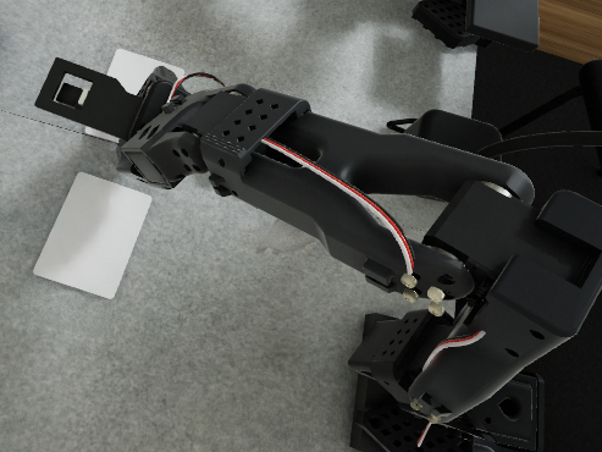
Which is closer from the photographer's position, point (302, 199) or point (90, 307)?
point (302, 199)

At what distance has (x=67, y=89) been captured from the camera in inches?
11.67

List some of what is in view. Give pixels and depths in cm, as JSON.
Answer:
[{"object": "white card", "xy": [89, 224], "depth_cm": 35.5}]

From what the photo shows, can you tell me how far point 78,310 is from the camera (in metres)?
0.340

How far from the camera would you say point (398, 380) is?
0.279 m

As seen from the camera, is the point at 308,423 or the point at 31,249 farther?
the point at 308,423

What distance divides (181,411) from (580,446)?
1245 mm

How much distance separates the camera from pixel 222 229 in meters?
0.390

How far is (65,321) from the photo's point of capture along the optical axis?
0.335m

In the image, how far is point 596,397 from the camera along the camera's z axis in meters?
1.314

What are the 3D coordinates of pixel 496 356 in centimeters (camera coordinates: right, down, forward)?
(6.8, 4.6, 18.3)

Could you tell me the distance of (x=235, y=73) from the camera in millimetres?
430

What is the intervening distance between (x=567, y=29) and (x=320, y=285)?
1.663 meters

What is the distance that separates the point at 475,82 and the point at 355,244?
1.455m

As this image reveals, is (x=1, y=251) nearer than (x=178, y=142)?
No

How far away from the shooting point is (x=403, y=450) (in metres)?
0.358

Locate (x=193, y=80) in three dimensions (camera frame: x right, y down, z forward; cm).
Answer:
(-9.7, -13.1, 41.6)

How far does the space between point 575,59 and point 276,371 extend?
1670 millimetres
